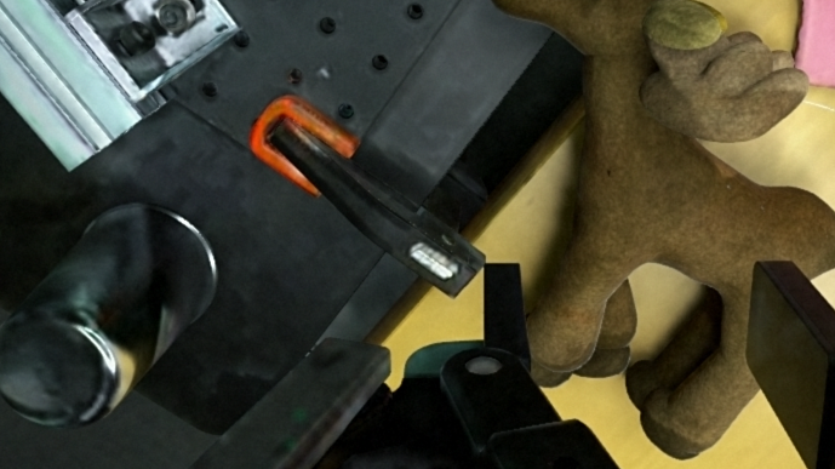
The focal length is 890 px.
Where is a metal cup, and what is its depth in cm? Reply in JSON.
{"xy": [106, 312], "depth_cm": 32.7}
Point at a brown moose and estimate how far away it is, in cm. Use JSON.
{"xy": [679, 64], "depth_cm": 30.8}
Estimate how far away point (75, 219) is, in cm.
40.3
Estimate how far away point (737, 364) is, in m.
0.35
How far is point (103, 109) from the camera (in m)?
0.33
